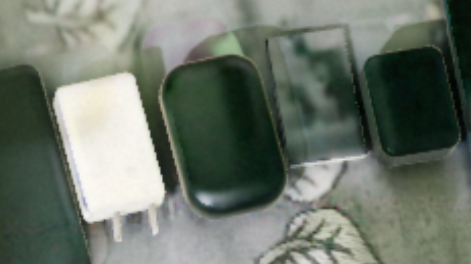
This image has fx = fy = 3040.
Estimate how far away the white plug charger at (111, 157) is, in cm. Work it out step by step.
Real size ≈ 7.5 cm
Endpoints: (91, 80), (126, 213)
Apparent size = √((126 − 91)² + (213 − 80)²) = 138 px
Distance = focal length × real size ÷ apparent size = 3040 × 7.5 ÷ 138 = 165.2 cm
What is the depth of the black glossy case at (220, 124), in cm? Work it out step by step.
Real size ≈ 8.9 cm
Endpoints: (204, 58), (243, 215)
Apparent size = √((243 − 204)² + (215 − 58)²) = 162 px
Distance = focal length × real size ÷ apparent size = 3040 × 8.9 ÷ 162 = 167.0 cm
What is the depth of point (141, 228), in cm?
167.5
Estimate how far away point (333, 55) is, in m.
1.70
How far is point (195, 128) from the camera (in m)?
1.66
